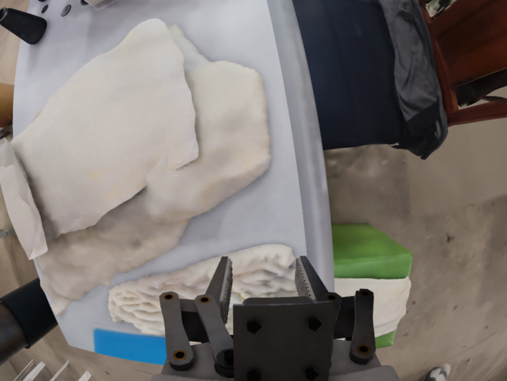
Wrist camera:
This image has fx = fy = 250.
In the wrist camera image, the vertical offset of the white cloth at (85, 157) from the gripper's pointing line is 0.088m up.
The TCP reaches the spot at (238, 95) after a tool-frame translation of 0.025m to the left, 0.148m up and 0.106m forward.
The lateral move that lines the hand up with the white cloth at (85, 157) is 0.191m to the left.
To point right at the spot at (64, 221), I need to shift 0.245m to the left and 0.011m up.
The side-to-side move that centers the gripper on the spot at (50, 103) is 0.275m to the left.
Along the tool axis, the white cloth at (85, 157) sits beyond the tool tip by 0.059m.
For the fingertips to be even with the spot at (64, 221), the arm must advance 0.062m.
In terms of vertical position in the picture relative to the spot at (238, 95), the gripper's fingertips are further down.
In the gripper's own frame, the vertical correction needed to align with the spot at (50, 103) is 0.162m up.
